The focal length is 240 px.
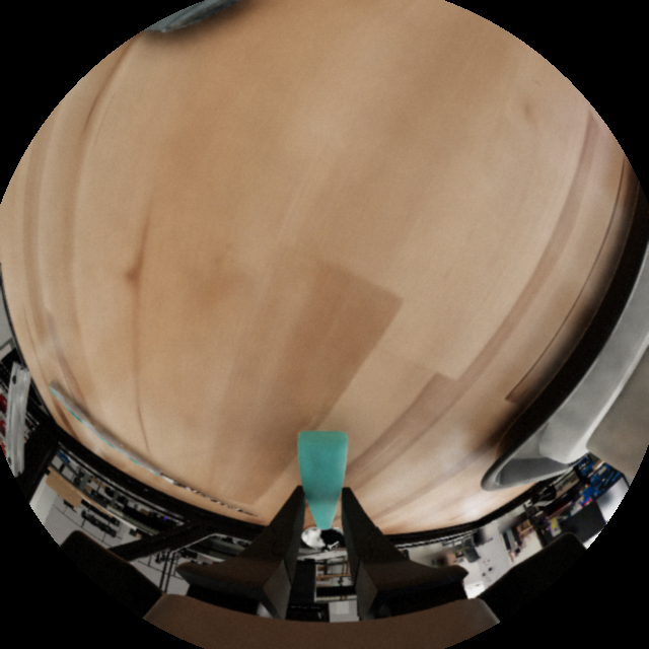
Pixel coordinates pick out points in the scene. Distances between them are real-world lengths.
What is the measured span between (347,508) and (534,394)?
0.408 feet

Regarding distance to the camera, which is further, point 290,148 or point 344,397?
point 344,397

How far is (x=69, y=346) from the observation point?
8.3 cm

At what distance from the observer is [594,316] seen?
0.070 m

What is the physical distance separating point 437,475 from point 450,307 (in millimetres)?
138

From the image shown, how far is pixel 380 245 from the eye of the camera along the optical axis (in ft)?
0.210

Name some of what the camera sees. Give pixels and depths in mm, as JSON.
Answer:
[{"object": "black tray", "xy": [524, 438], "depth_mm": 82}, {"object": "knife", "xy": [154, 471], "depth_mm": 136}, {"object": "spoon", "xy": [318, 454], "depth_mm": 77}]

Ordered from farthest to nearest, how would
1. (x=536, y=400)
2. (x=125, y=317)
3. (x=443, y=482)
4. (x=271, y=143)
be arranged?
(x=443, y=482)
(x=536, y=400)
(x=125, y=317)
(x=271, y=143)

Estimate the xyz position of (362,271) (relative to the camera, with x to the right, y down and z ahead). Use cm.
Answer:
(1.1, -1.5, 6.8)

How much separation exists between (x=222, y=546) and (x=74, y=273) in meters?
0.625

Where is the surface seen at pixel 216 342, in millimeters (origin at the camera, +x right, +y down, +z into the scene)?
(-39, 6, 79)

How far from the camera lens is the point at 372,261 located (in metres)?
0.066

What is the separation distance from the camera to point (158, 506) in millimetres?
164

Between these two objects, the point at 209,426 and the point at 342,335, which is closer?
the point at 342,335

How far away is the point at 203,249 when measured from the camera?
0.064 meters

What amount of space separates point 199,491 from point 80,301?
0.611ft

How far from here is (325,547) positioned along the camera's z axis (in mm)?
160

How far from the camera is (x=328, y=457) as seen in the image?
7.8 centimetres
